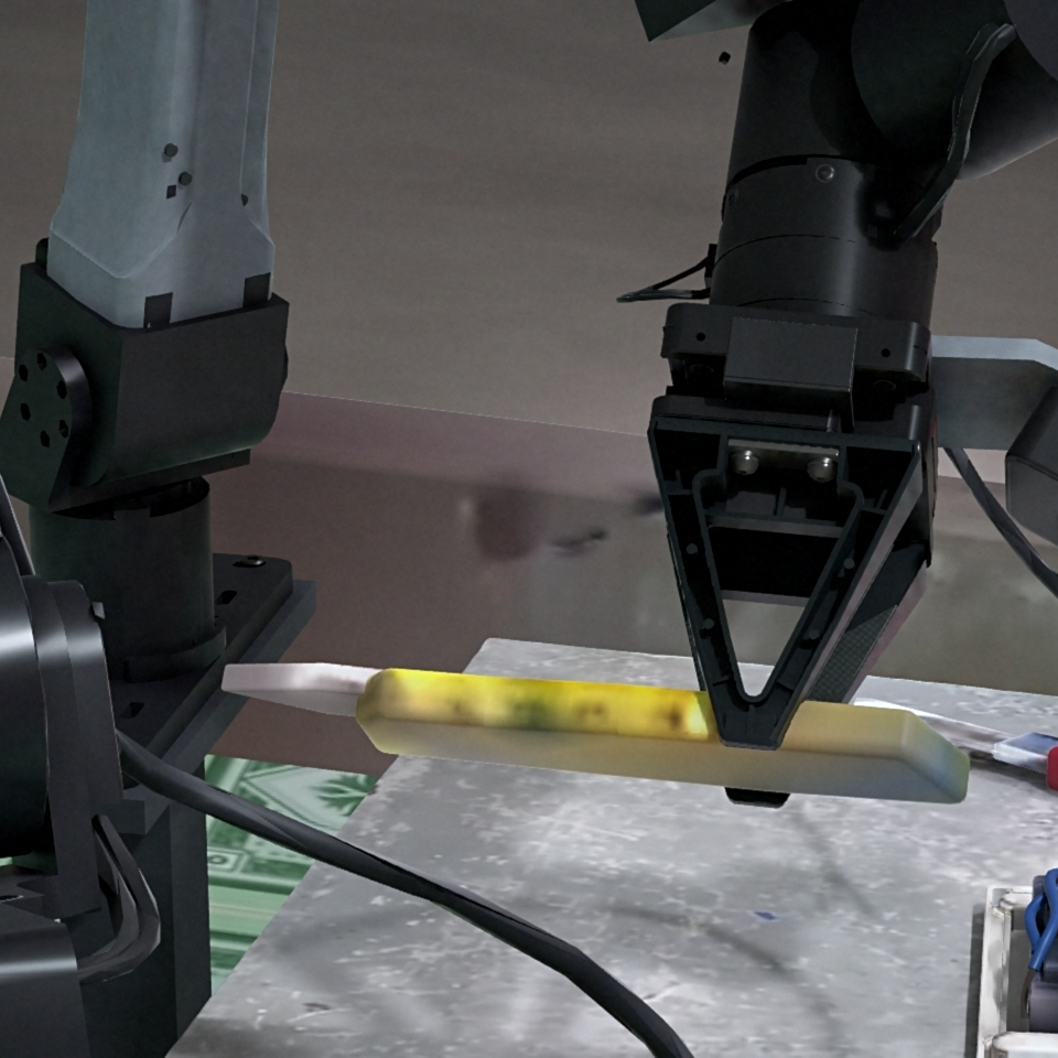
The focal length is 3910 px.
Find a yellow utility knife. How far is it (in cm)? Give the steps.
Location: (628, 738)
Edges: (292, 705), (969, 759)
Span in the image = √((969 - 292)² + (759 - 705)²) = 679 px
True span ≈ 16.9 cm
Depth = focal length · true span / span in the image = 3910 · 16.9 / 679 = 97.3 cm
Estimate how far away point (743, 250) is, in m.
0.990
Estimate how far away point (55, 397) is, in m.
1.286
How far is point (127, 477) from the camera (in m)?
1.323
